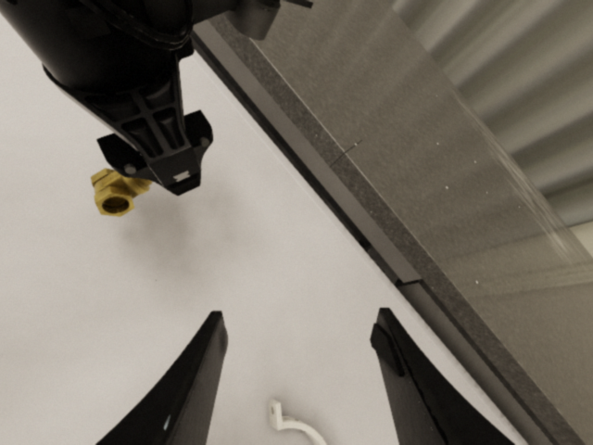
> Camera-to-point at (9, 355) range? Report lengths in centimeters. Digits only.
19.2
> Estimate the distance from the camera to the point at (514, 16). Report lengths in centimeters. Digits only.
54.8
> distance from camera to the point at (395, 191)? Report lengths in centimeters. Digits only.
34.2
> What depth would a depth sensor at the camera report for the point at (319, 80)? Report lengths in centimeters. Digits only.
35.6
> From this vantage point, how far off is the point at (134, 430)? Report lengths in centimeters. Digits only.
6.8
> Report the depth value at the point at (232, 375). Report lengths in centimeters. Digits only.
25.6
